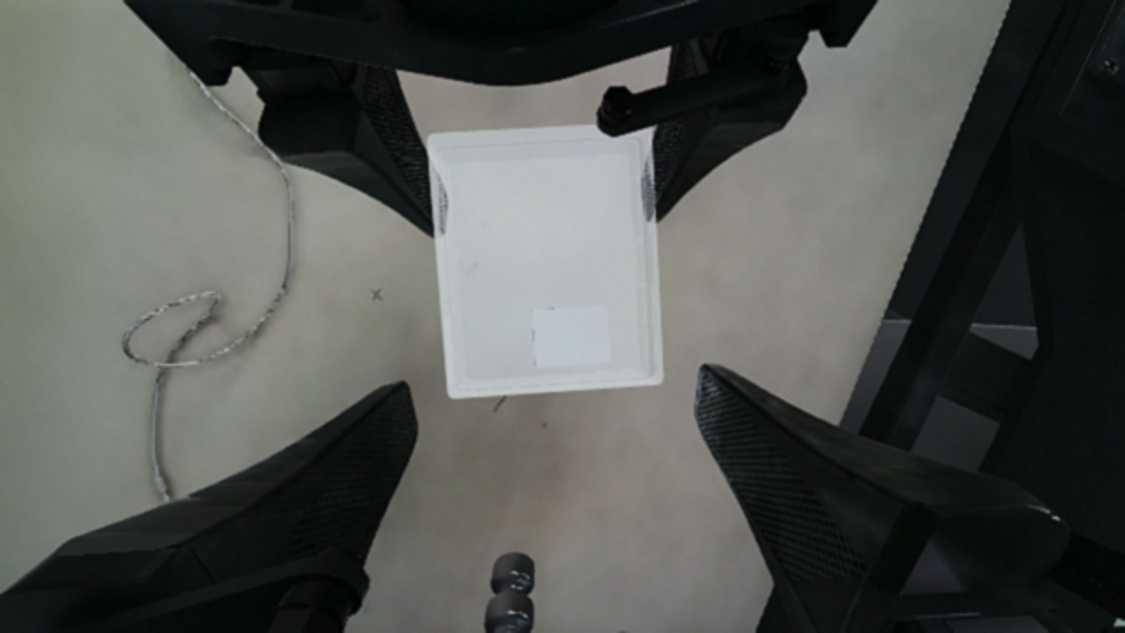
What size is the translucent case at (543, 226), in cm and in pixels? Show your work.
Real size ~ 10.6 cm
Edges: (538, 128), (553, 391)
Size in pixels = sqrt((553 - 538)**2 + (391 - 128)**2) = 263 px
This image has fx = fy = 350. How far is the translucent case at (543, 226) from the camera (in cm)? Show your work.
Depth = focal length * real size / size in pixels = 350 * 10.6 / 263 = 14.1 cm
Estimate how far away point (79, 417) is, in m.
0.223
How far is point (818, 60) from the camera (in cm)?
22.6
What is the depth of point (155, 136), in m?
0.218
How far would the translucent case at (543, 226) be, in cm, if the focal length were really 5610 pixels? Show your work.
Depth = focal length * real size / size in pixels = 5610 * 10.6 / 263 = 226.1 cm
